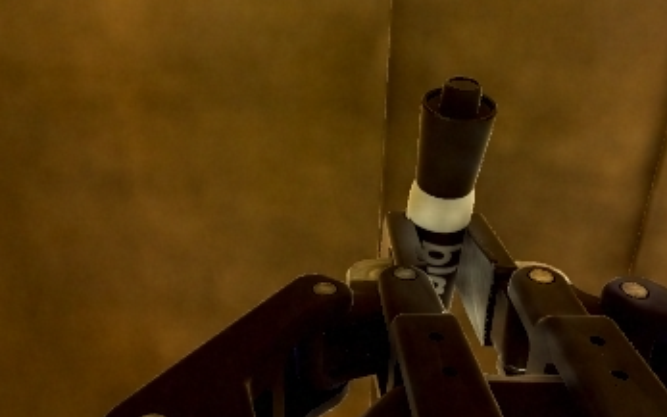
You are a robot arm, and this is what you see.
How far away does the spot at pixel (421,291) sit from the point where this was shot in inches? Round it. About 5 in.
Pick the nearer of the spot at pixel (641,402) and the spot at pixel (571,310). The spot at pixel (641,402).
In this picture, how far from the camera is the spot at pixel (650,179) in inches? Round it. About 9 in.
Along the viewing direction, how far away is the spot at pixel (619,68) in inches? Round it. About 8 in.
Kindly provide the distance between the spot at pixel (154,37) and the spot at pixel (641,402). Measure in inches. Round it. About 7 in.
